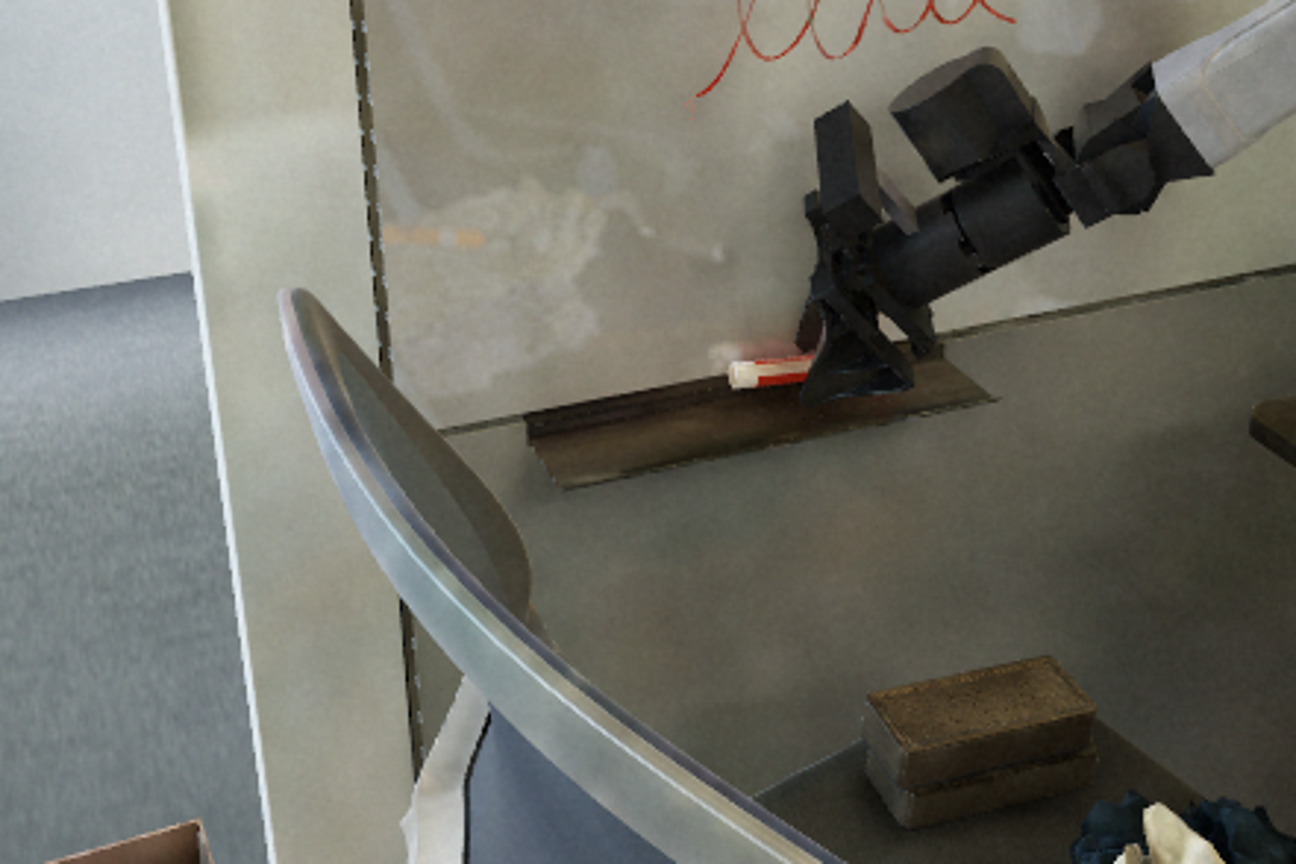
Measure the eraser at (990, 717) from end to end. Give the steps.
Real size ≈ 13.2 cm
Opposite edges: (867, 745), (1088, 696)
Size in the image = √((1088 − 867)² + (745 − 696)²) = 226 px
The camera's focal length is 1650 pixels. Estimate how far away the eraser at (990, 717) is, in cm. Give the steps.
Depth = focal length × real size ÷ size in the image = 1650 × 13.2 ÷ 226 = 96.4 cm
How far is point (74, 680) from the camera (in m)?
2.283
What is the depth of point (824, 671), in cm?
123.7
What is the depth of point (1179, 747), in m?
1.401
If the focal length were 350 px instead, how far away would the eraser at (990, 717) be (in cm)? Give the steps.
Depth = focal length × real size ÷ size in the image = 350 × 13.2 ÷ 226 = 20.4 cm
